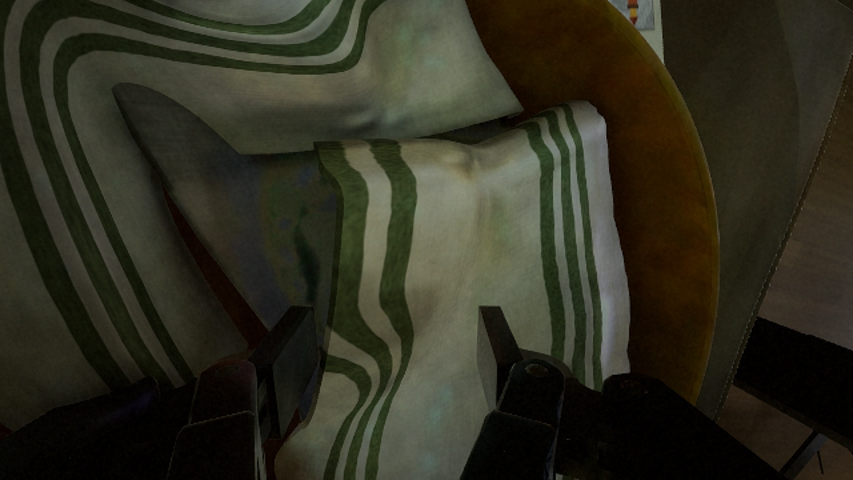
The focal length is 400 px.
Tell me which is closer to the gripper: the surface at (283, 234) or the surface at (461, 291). surface at (461, 291)
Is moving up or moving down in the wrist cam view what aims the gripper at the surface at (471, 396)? down
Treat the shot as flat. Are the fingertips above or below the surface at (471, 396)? above
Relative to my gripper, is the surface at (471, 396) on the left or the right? right
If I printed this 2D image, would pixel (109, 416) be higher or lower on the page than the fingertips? lower
